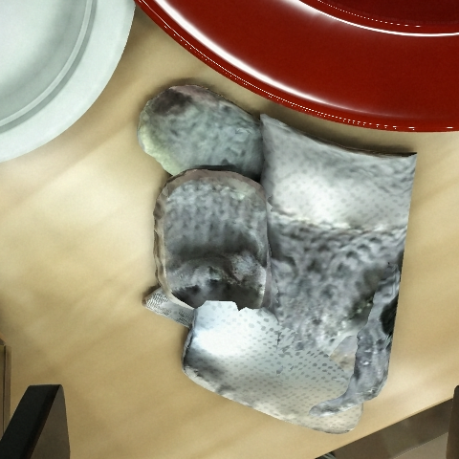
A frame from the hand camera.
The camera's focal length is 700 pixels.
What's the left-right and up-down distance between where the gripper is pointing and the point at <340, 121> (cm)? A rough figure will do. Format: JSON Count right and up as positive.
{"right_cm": 3, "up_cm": 4}
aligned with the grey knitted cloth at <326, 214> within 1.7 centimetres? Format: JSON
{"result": false}
